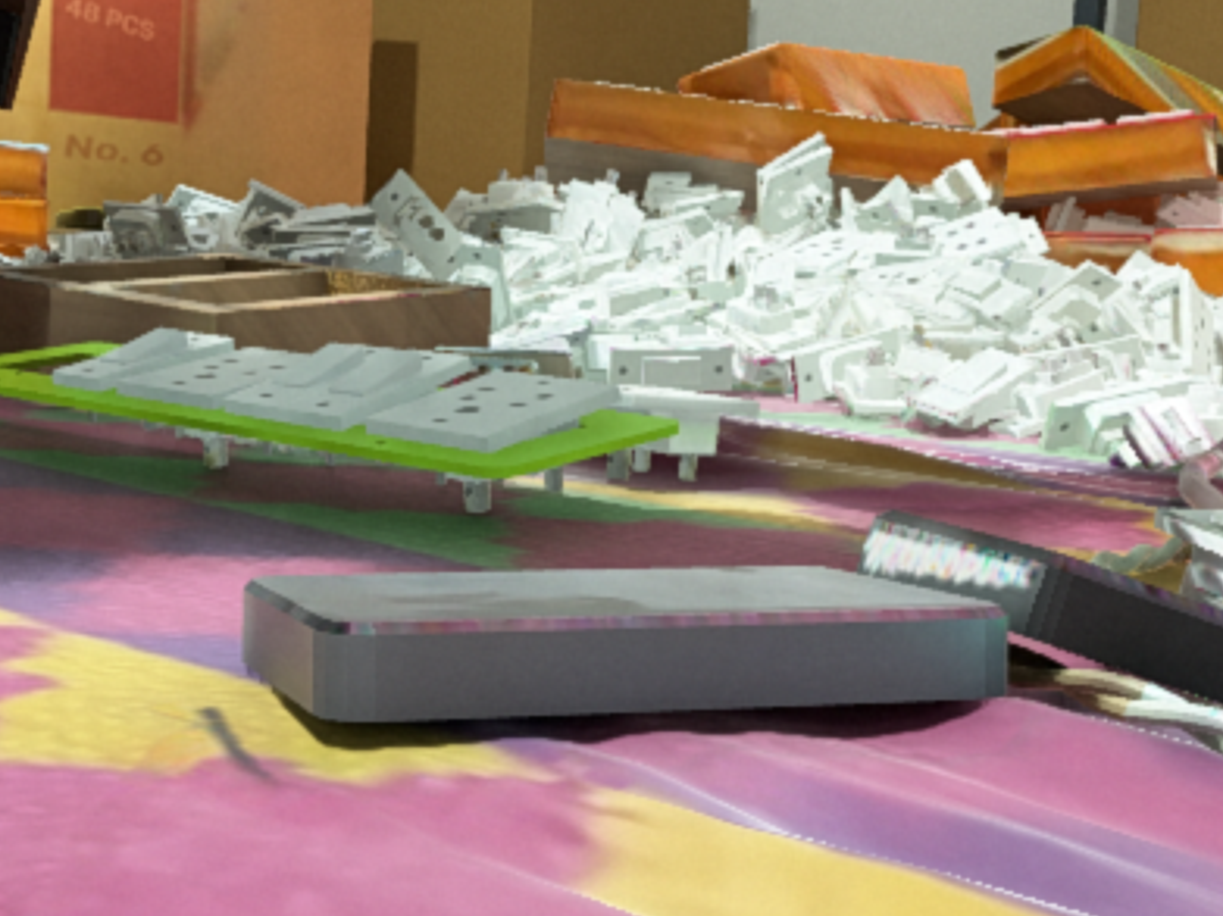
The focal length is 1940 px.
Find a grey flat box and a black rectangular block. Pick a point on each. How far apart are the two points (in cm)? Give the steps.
Grey flat box: pixel (886, 651), depth ≈ 28.7 cm
Black rectangular block: pixel (1083, 604), depth ≈ 29.5 cm
Offset across the image ≈ 3.3 cm
Depth offset = 29.5 - 28.7 = 0.8 cm
Straight-line distance = √(offset across the image² + depth offset²) = √(3.3² + 0.8²) = 3.4 cm
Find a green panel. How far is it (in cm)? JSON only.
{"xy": [508, 432], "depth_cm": 48.1}
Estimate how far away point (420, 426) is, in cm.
49.1
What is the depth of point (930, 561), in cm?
32.4
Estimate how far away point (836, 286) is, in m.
0.959
